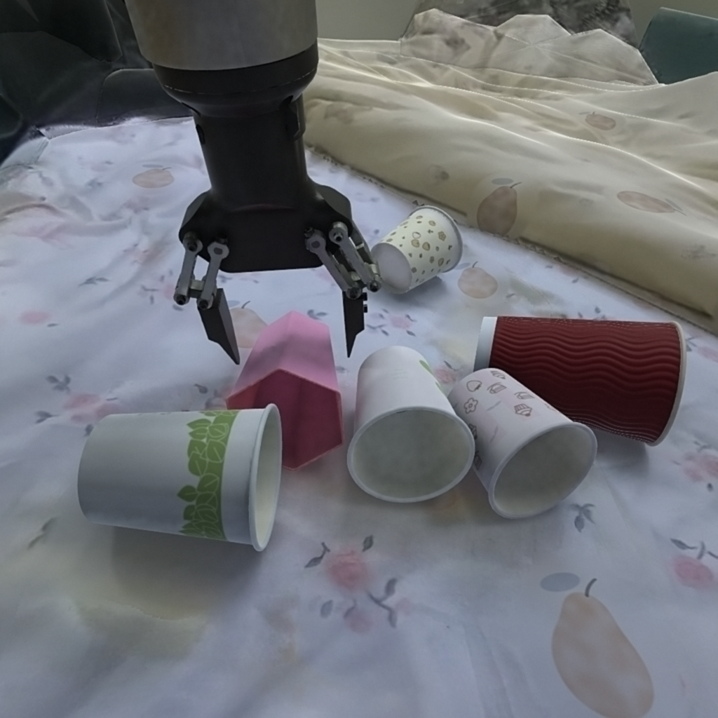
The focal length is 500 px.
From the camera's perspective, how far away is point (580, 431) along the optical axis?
0.932ft

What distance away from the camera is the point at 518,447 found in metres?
0.26

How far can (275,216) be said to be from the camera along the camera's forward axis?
0.846ft

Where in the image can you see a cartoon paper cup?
[512, 468]

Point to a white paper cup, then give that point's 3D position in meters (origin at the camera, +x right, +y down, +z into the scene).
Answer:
(156, 485), at (-0.091, 0.057, 0.222)

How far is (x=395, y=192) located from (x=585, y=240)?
258 mm

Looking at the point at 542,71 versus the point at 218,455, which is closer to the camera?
the point at 218,455

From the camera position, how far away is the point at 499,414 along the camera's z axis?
0.28 metres

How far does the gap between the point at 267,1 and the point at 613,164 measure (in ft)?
1.92

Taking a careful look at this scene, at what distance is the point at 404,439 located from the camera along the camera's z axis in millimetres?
329

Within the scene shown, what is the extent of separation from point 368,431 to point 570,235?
0.36 m

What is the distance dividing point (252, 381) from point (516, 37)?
1.29m

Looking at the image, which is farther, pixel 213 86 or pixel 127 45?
pixel 127 45

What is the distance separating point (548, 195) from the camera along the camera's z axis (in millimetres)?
558

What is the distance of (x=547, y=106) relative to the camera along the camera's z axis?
907 millimetres

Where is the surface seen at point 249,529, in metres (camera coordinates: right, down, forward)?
(-0.049, 0.077, 0.223)

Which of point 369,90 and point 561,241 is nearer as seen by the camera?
point 561,241

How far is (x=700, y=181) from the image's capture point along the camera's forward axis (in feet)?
2.14

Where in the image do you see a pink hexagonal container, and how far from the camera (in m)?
(304,402), 0.350 m

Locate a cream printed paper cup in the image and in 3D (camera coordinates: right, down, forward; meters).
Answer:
(407, 266), at (0.044, -0.085, 0.458)

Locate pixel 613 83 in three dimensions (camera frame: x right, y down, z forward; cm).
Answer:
(57.8, -62.6, 112.6)
